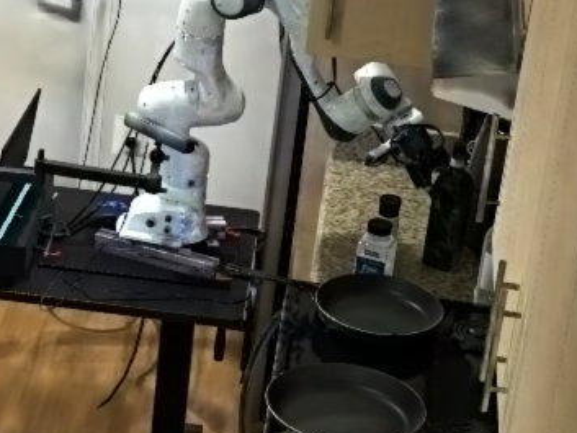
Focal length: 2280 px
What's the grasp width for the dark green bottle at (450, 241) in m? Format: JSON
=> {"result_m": 0.09}
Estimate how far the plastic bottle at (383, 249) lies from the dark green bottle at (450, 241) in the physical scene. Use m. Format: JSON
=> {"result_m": 0.23}
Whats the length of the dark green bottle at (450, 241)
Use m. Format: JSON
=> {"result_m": 0.27}
